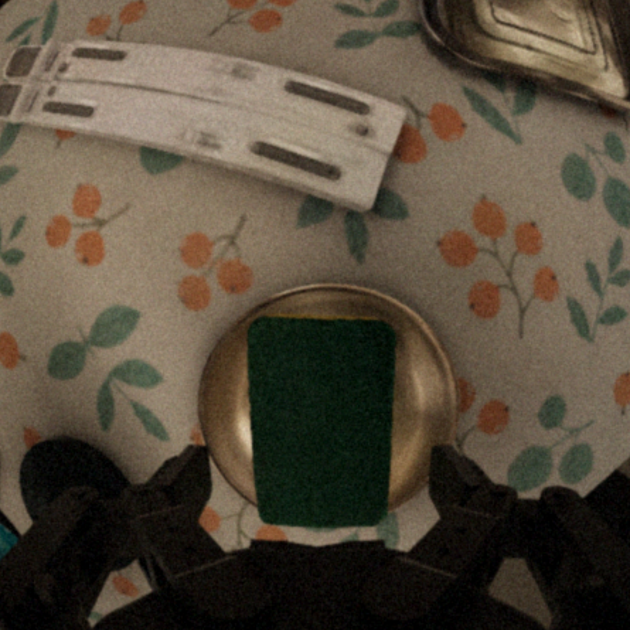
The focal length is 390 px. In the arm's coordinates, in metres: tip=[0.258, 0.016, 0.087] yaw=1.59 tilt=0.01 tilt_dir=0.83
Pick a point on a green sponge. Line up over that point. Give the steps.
Green sponge: at (312, 477)
Spot straight below the gripper: (319, 436)
Offset right in the image ≈ -0.004 m
Offset up in the image ≈ -0.022 m
Image right, in the arm's axes = (cos(yaw), sin(yaw)) = (cos(1.59), sin(1.59)) = (-0.019, 1.000)
Image up, in the arm's axes = (-sin(yaw), cos(yaw)) = (-1.000, -0.019)
Move = offset right × image right + offset up × image up = -0.004 × (-0.019, 1.000) + (-0.022) × (-1.000, -0.019) = (0.022, -0.004) m
New position = tip + move = (0.258, 0.016) + (0.022, -0.004) = (0.280, 0.012) m
Length of the move = √(0.022² + (-0.004)²) = 0.022 m
Lined up to begin with (within 0.02 m)? 0.022 ≥ 0.02, so no
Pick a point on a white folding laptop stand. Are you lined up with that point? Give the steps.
White folding laptop stand: at (169, 106)
Spot straight below the gripper: (319, 436)
Offset right in the image ≈ -0.083 m
Offset up in the image ≈ 0.168 m
Image right, in the arm's axes = (cos(yaw), sin(yaw)) = (cos(1.59), sin(1.59)) = (-0.019, 1.000)
Image up, in the arm's axes = (-sin(yaw), cos(yaw)) = (-1.000, -0.019)
Move = offset right × image right + offset up × image up = -0.083 × (-0.019, 1.000) + 0.168 × (-1.000, -0.019) = (-0.166, -0.086) m
New position = tip + move = (0.258, 0.016) + (-0.166, -0.086) = (0.092, -0.070) m
Length of the move = √((-0.166)² + (-0.086)²) = 0.187 m
Lined up (within 0.02 m)? 0.187 ≥ 0.02, so no
